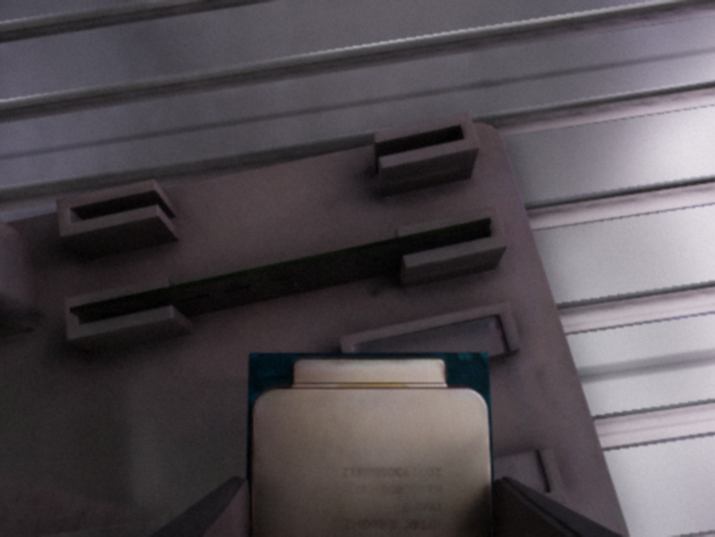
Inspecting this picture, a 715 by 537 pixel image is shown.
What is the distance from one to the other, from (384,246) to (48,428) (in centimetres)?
13.0

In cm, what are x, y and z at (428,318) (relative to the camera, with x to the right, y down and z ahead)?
(2.3, 1.6, 22.0)

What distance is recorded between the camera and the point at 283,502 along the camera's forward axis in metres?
0.12

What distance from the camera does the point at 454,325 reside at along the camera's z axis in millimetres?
221

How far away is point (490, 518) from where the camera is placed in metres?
0.12

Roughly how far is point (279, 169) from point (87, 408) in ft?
0.36

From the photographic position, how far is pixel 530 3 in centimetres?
28.2

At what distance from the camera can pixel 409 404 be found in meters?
0.12

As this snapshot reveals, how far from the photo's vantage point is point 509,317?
21.9 cm

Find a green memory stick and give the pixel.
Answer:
(239, 294)

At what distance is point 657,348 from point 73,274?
0.688 feet

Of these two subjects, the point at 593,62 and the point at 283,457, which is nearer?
the point at 283,457

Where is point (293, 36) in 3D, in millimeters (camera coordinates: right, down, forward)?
(-27, -97, 281)

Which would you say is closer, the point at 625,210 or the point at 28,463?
the point at 28,463

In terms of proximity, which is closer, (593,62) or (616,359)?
(616,359)

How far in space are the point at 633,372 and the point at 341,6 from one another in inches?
7.34

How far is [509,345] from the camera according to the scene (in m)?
0.22

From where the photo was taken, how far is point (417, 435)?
120 mm
